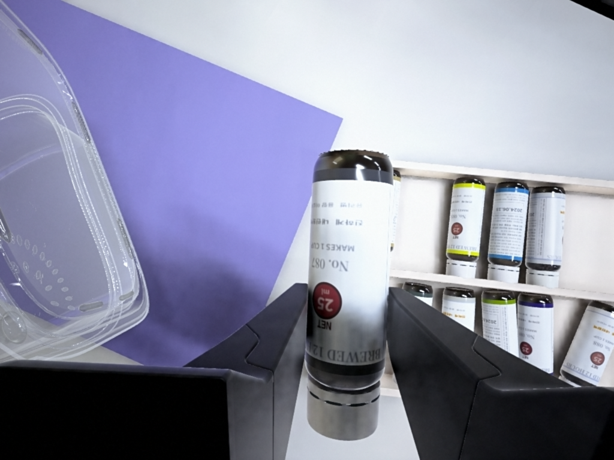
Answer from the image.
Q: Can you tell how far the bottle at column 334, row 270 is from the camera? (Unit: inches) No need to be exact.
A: 4 in.
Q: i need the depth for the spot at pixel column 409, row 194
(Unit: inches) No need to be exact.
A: 12 in.
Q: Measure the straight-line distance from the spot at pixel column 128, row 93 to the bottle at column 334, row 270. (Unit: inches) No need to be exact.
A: 12 in.
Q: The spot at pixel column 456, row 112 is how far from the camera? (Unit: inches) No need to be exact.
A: 12 in.
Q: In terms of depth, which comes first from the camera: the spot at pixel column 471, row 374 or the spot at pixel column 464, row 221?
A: The spot at pixel column 471, row 374.
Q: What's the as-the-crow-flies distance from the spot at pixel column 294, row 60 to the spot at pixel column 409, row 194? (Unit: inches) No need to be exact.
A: 6 in.
